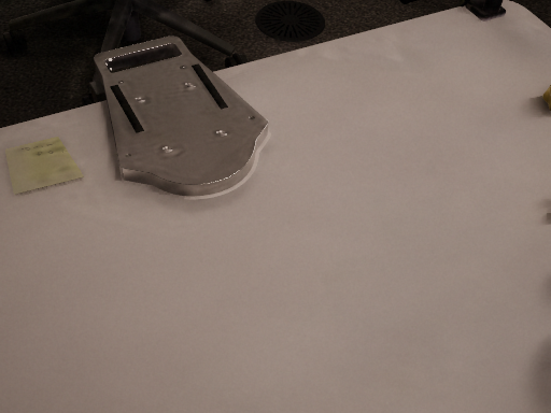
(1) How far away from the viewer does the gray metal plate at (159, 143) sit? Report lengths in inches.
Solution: Approx. 32.3 in
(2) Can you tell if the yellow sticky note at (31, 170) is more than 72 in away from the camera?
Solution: No
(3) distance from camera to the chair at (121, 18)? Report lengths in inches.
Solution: Approx. 72.5 in
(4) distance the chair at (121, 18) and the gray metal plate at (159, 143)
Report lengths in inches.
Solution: Approx. 44.9 in
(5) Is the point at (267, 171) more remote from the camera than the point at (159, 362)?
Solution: Yes
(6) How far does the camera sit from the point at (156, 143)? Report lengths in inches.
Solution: Approx. 32.3 in
